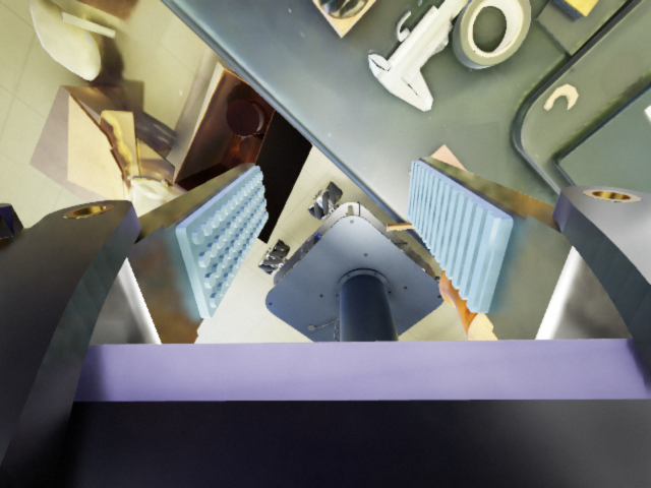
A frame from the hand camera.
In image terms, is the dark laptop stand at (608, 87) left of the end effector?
nope
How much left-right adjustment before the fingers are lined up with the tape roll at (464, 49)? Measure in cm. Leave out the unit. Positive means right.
11.5
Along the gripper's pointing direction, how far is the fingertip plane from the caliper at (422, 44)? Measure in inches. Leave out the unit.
8.2
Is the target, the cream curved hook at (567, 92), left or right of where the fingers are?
right
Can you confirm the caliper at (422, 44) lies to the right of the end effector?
yep
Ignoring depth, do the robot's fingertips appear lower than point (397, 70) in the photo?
yep
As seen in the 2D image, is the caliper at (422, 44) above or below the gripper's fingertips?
above
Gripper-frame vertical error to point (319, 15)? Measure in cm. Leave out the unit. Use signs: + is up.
10.5
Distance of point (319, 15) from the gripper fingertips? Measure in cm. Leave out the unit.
24.1
